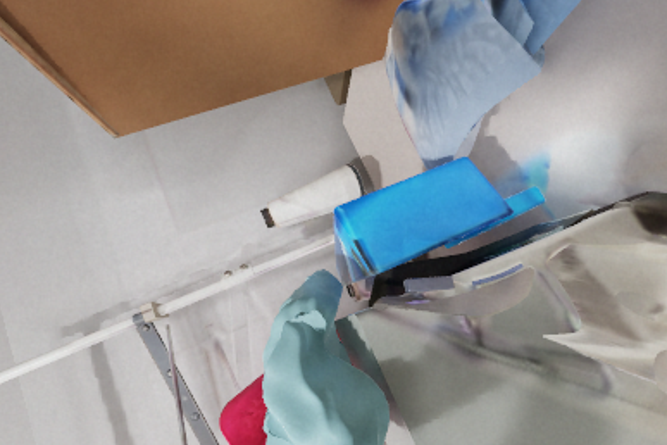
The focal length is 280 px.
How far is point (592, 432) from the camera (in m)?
0.18
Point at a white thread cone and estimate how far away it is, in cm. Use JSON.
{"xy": [326, 200], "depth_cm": 49.0}
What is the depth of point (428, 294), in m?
0.18
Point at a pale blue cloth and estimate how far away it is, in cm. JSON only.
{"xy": [347, 437], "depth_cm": 14.0}
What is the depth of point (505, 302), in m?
0.17
